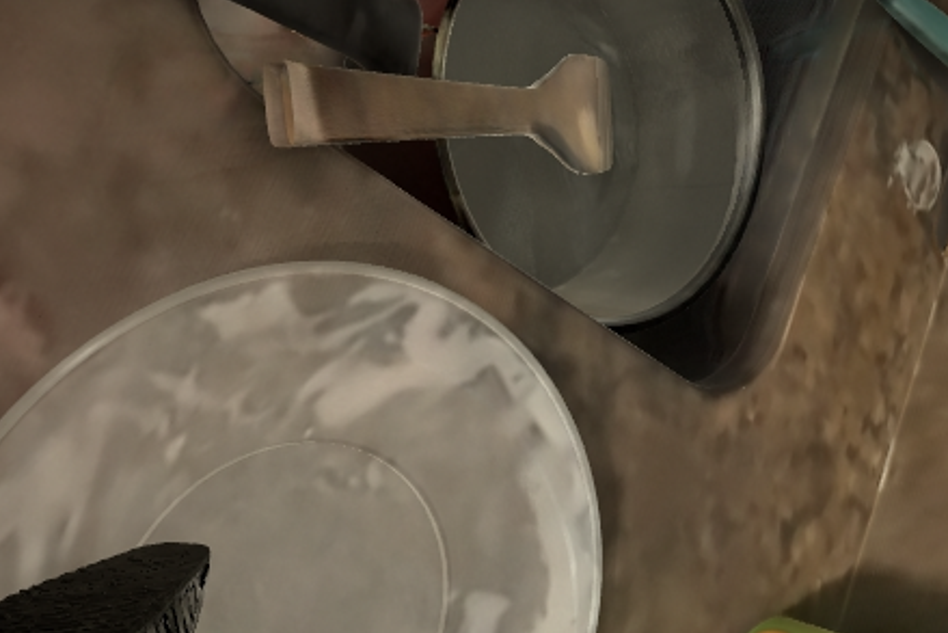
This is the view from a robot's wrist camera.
[request] Within 5 cm, is the end effector aimed at the wooden utensil @ (569, 100)? Yes or no?
[reply] no
[request] displacement to the point at (813, 128), fingertip origin, gripper axes
Measure in cm.
[reply] 13.1 right, then 7.6 up, then 37.9 forward
[request] If the end effector wanted to touch the teal squeegee @ (925, 29), how should it shift along each of its own axes? Measure in cm.
[reply] 18.7 right, then 12.5 up, then 37.4 forward
[request] does the gripper need to shift left to line up with the point at (823, 83)
Yes or no?
[reply] no
